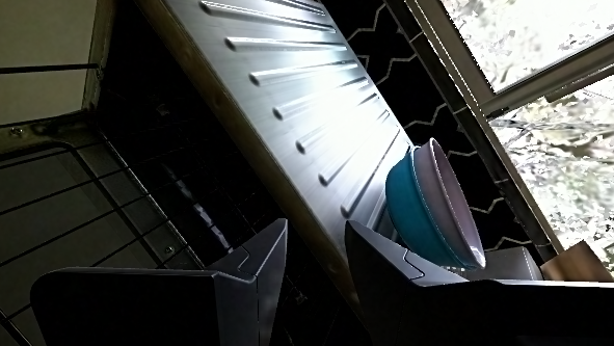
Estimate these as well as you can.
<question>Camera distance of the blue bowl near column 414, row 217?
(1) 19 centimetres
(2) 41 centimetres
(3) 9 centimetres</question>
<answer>1</answer>
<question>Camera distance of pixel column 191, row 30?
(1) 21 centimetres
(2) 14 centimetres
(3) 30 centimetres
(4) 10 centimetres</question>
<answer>2</answer>
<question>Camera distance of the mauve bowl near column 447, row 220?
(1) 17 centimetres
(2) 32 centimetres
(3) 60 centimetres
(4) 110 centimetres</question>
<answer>1</answer>
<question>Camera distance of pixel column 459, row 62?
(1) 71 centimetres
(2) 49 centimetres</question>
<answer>2</answer>
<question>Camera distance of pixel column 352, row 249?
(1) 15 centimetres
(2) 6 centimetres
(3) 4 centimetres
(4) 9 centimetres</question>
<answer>4</answer>
